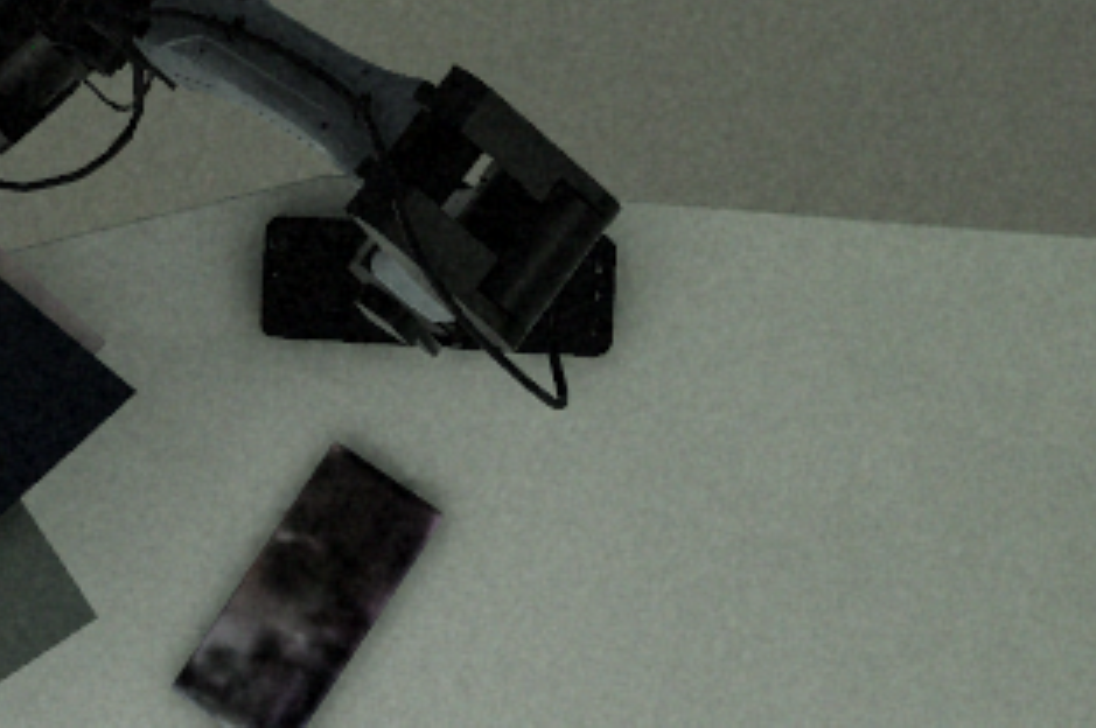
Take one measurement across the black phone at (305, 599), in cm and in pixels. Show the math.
True size: about 7.5 cm
Edges: (252, 564), (363, 638)
Size in pixels = sqrt((363 - 252)^2 + (638 - 564)^2) = 133 px
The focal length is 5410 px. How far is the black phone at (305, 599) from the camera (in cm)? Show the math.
Distance = focal length * true size / size in pixels = 5410 * 7.5 / 133 = 305.1 cm
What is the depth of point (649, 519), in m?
3.078
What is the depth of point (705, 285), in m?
3.093
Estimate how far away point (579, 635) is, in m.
3.069
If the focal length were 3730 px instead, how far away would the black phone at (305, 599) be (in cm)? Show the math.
Distance = focal length * true size / size in pixels = 3730 * 7.5 / 133 = 210.3 cm
